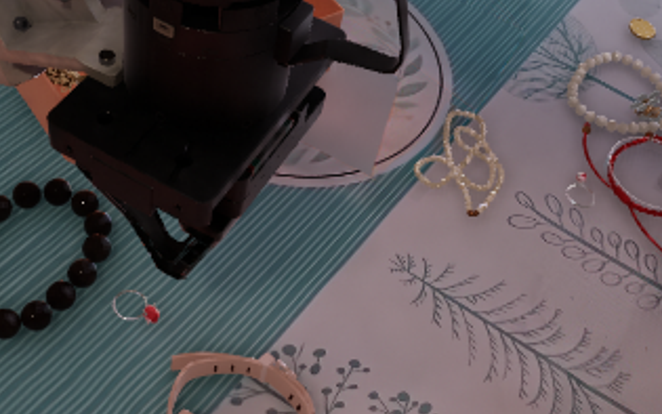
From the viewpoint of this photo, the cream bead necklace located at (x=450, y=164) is 59.1 cm away.
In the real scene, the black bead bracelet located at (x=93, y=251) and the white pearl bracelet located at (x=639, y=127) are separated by 36.4 cm, point to point.
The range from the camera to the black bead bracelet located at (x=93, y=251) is 49.4 cm.
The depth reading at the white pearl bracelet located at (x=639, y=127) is 63.9 cm.
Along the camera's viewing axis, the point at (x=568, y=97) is 64.8 cm out.
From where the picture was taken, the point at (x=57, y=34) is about 34.2 cm away.
